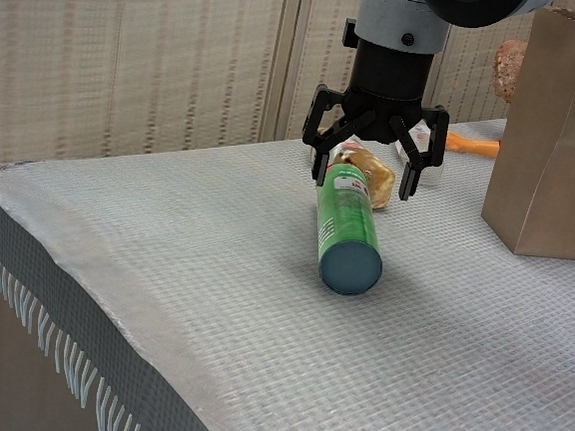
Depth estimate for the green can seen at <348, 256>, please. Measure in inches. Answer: 29.9 inches
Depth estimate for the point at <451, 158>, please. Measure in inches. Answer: 48.2 inches
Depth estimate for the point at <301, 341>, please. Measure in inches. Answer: 27.2 inches
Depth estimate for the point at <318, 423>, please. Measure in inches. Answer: 23.4 inches
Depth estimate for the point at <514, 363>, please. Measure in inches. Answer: 28.5 inches
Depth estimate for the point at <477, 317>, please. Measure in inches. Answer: 31.0 inches
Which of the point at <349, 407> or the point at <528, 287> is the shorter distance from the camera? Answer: The point at <349, 407>
